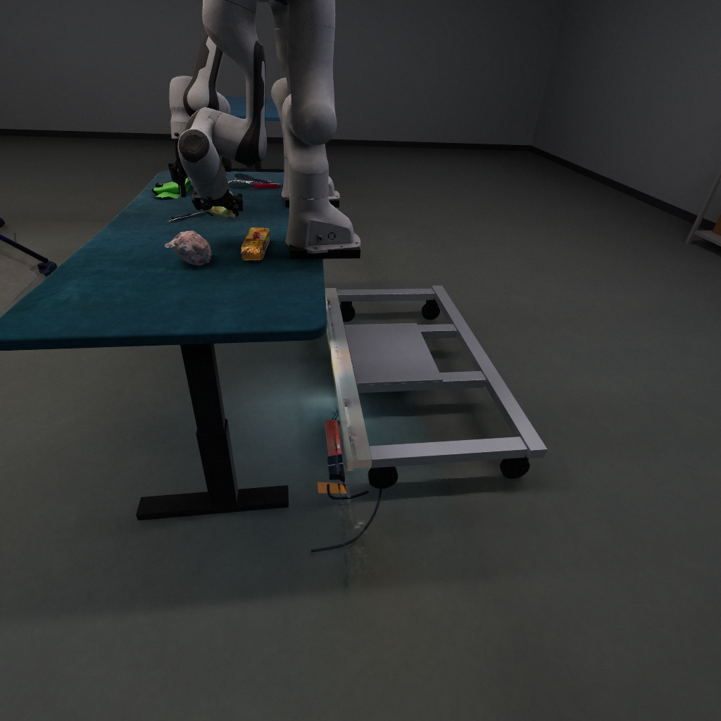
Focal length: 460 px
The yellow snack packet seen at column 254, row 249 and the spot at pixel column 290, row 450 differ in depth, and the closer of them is the yellow snack packet seen at column 254, row 249.
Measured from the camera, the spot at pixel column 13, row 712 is 3.3 feet away.
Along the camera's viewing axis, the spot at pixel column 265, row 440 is 5.6 feet out.
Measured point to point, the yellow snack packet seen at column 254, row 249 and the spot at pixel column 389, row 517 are 3.0 feet apart.
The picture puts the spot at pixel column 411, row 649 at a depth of 3.8 feet.
